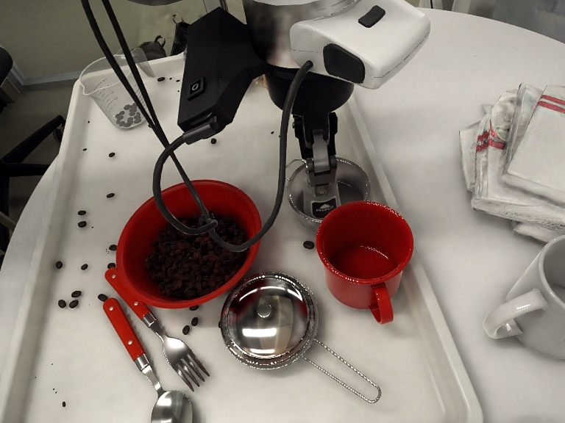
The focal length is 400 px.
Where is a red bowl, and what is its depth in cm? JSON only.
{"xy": [150, 222], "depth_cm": 47.7}
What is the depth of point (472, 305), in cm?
41.1
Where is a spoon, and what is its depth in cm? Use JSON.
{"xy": [176, 410], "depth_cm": 38.4}
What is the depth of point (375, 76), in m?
0.248
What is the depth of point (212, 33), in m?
0.322
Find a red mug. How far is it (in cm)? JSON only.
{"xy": [377, 233], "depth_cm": 43.0}
